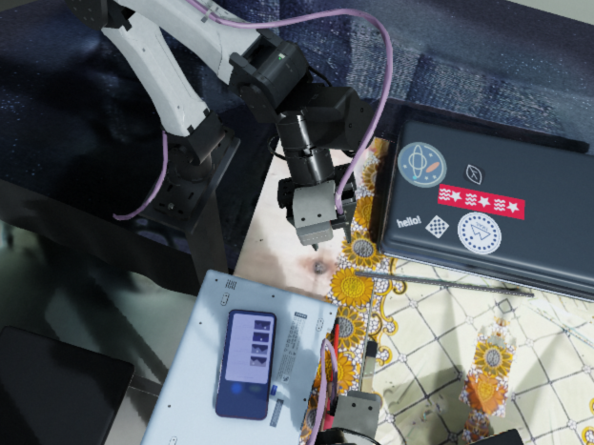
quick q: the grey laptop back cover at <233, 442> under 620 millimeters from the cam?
No
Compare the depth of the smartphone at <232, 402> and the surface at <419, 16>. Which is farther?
The surface at <419, 16>
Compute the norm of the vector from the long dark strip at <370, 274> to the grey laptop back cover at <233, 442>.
348 millimeters
